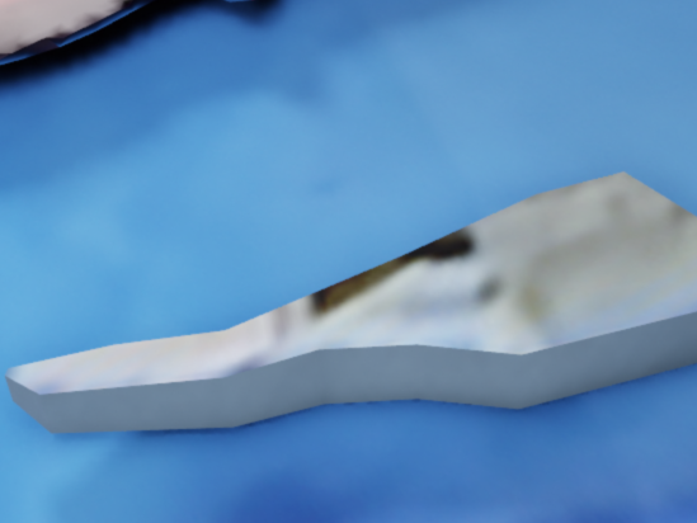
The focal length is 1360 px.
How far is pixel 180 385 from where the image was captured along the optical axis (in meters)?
0.194

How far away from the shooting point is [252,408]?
0.654ft

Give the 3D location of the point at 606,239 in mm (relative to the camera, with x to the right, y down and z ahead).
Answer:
(40, -3, 212)

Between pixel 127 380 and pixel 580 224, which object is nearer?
pixel 127 380

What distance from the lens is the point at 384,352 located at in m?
0.197

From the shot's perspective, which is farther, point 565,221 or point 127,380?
point 565,221

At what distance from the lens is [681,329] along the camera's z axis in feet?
0.658

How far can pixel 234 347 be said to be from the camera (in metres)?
0.198

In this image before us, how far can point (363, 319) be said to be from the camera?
0.660 ft

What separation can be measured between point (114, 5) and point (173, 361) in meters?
0.100

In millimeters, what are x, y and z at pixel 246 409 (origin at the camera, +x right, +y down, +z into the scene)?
(-15, 22, 199)

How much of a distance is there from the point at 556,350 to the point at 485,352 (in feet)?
0.034

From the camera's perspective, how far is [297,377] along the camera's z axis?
19.9 cm

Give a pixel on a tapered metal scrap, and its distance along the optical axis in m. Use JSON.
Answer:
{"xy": [593, 268], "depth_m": 0.207}

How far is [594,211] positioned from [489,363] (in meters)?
0.036

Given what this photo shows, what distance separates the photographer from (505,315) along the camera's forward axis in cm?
20.0
